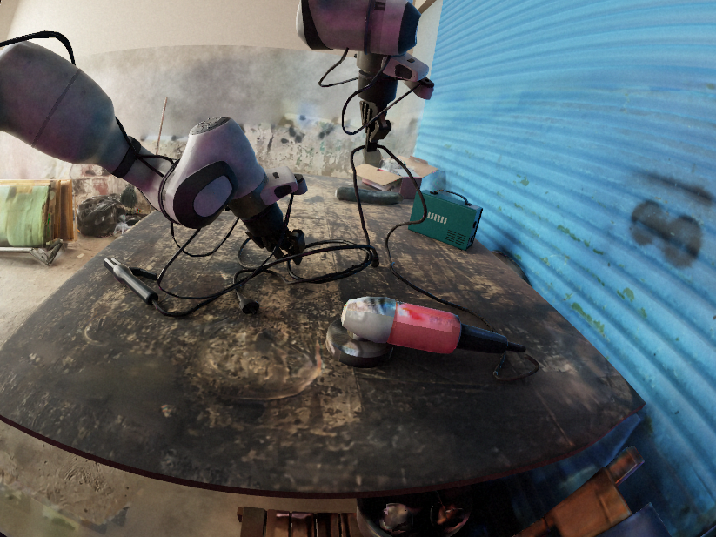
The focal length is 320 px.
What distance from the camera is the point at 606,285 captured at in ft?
2.178

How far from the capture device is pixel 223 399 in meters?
0.366

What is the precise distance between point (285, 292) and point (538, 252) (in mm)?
815

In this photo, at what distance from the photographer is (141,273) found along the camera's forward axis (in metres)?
0.561

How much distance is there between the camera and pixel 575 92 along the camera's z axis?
0.753m

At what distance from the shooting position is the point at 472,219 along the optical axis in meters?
1.007

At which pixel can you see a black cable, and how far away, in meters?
(375,257), 0.751 meters

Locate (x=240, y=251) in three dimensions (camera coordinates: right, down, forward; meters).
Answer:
(-0.282, -0.041, 0.745)

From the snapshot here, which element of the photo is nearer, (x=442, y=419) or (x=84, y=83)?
(x=84, y=83)

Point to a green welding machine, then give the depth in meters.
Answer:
(453, 218), 1.043 meters

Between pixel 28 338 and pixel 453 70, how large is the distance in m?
2.209

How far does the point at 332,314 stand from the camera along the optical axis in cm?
59.2

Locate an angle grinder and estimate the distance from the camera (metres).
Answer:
(351, 338), 0.495 metres

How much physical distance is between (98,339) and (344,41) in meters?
0.582

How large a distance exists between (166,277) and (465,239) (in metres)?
0.886

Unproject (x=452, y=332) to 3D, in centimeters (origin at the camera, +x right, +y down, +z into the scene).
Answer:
(14.0, 9.4, 45.9)

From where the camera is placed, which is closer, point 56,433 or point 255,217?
point 56,433

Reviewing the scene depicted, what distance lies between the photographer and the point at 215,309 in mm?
534

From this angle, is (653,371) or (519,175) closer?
(653,371)

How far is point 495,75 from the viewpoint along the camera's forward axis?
48.38 inches
